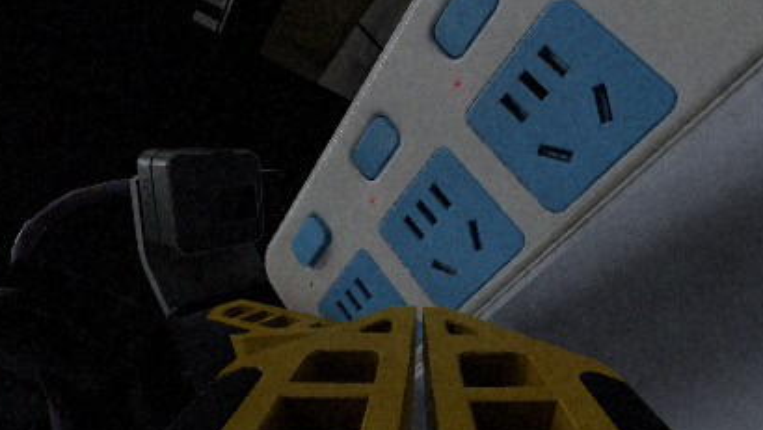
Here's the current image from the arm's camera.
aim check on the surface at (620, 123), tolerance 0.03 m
no

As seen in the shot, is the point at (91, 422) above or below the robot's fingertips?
below

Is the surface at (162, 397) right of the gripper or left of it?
left

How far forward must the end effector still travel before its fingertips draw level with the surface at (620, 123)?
about 0.022 m

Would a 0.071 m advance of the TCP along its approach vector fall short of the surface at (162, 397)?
no

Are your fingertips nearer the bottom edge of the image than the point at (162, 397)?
no

